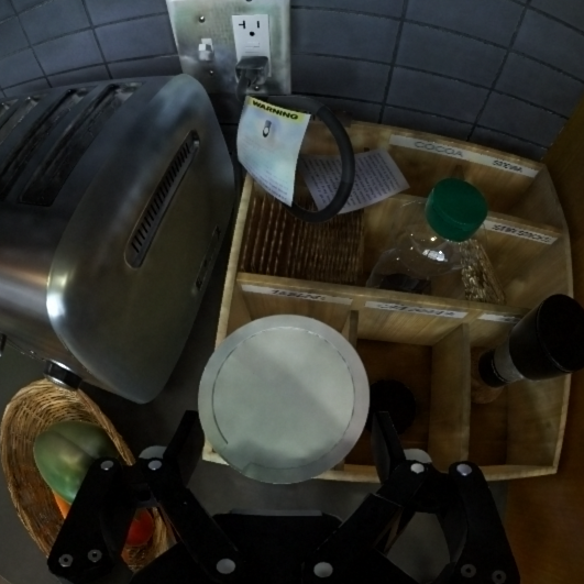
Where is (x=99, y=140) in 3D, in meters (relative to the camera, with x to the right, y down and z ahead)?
(-0.129, -0.100, 0.188)

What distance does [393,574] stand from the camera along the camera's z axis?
0.070 m

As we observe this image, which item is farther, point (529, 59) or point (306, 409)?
point (529, 59)

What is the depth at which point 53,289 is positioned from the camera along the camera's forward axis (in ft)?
0.506

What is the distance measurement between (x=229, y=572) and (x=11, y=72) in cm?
52.4

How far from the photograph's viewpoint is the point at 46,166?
19.0cm

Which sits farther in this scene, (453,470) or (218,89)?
(218,89)

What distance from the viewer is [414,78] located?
0.258 m

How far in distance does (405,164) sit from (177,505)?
0.341 meters

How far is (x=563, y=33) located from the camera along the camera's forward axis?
16.3 centimetres

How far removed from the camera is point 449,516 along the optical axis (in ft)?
0.327

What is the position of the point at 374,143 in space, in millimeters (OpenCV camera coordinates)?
(79, -144, 304)

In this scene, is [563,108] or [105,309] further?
[563,108]

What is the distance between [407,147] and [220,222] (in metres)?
0.200

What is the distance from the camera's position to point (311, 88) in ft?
0.958

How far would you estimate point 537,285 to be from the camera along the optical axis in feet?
0.927

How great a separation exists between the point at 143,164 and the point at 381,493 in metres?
0.216
